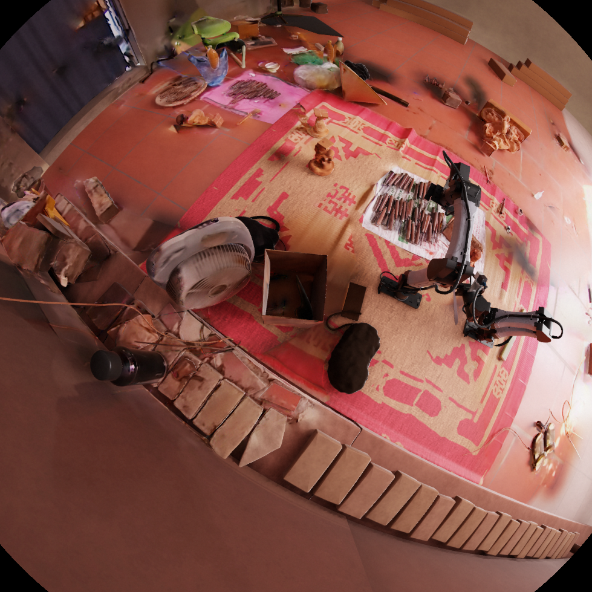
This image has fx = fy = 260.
The white sack sheet at 432,251 and the round grey fan at 190,263 are 102.4 centimeters apart.
The distance from the camera to the white sack sheet at 432,251 comes out to 110.5 centimeters.
The range from the camera to the black flask at 142,363 is 64.5 centimeters.
